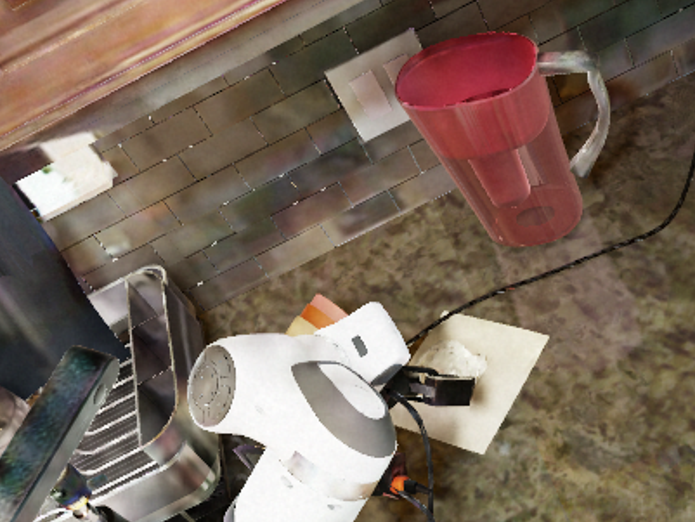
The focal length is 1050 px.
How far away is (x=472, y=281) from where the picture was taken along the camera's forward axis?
1.261 meters

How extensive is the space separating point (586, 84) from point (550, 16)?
11.7 centimetres

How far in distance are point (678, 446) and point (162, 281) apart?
61.4 cm

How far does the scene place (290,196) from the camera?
133.8 centimetres

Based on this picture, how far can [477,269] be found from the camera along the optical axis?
4.168 ft

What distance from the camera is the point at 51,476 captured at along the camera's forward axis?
744 mm

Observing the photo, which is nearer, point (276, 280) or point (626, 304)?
point (626, 304)

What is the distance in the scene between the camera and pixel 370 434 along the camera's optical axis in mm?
847

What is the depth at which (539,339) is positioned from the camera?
3.797ft

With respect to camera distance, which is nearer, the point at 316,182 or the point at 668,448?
the point at 668,448

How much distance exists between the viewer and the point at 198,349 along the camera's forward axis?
1.264 metres

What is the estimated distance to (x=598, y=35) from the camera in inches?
50.09

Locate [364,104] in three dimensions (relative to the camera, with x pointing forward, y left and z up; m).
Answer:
(1.262, -0.021, 0.187)

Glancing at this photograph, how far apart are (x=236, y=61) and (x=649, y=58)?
2.129ft

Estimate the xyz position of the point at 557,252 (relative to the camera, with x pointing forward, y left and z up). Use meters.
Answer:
(1.234, -0.247, 0.010)

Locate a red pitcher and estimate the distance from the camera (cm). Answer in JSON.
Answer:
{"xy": [500, 150], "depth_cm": 113.1}

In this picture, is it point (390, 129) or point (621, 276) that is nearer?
point (621, 276)

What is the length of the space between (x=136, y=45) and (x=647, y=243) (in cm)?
63.8
